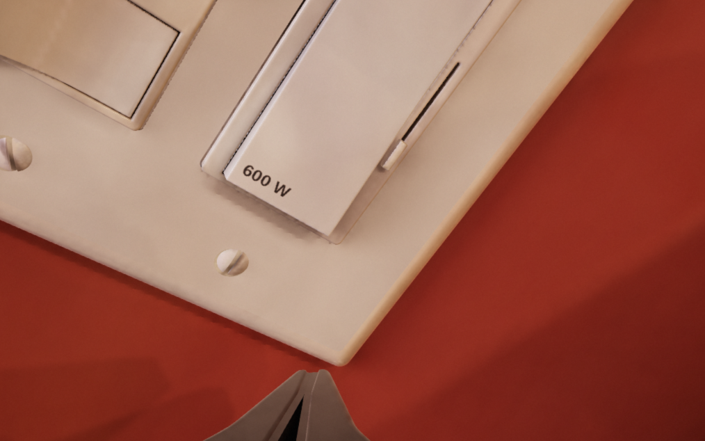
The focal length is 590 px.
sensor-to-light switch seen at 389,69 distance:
112mm
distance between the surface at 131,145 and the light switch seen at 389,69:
50mm
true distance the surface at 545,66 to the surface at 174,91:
73mm
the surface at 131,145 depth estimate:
111mm
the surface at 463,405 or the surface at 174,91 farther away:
The surface at 463,405
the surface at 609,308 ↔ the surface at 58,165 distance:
141mm
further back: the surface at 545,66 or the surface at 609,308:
The surface at 609,308
